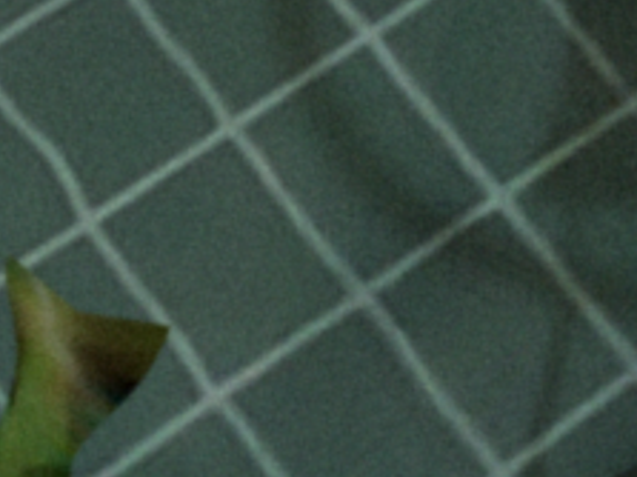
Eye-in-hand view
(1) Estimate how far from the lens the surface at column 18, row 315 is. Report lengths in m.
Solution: 0.073
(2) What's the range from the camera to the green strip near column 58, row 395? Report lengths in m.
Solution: 0.074
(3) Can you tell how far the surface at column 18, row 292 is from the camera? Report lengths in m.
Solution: 0.073
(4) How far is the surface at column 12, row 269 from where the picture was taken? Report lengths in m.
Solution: 0.073
